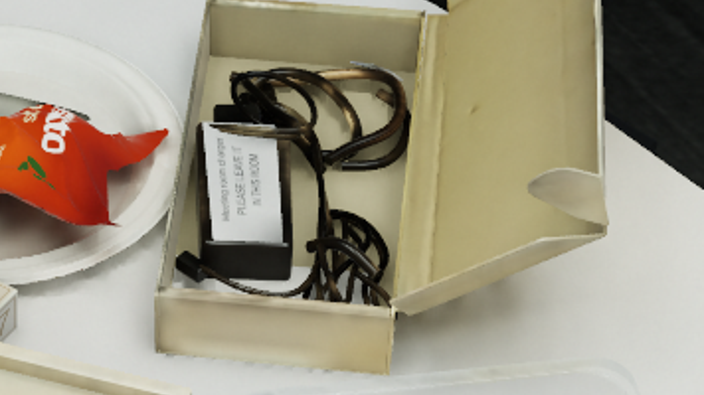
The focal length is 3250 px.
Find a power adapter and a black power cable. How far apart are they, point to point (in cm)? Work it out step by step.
Power adapter: at (232, 164), depth ≈ 177.0 cm
Black power cable: at (293, 78), depth ≈ 185.6 cm
Offset in the image plane ≈ 6.3 cm
Depth offset = 185.6 - 177.0 = 8.6 cm
Total distance = √(offset in the image plane² + depth offset²) = √(6.3² + 8.6²) = 10.7 cm
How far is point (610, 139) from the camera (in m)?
1.836
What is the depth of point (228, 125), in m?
1.789
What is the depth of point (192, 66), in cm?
188.4
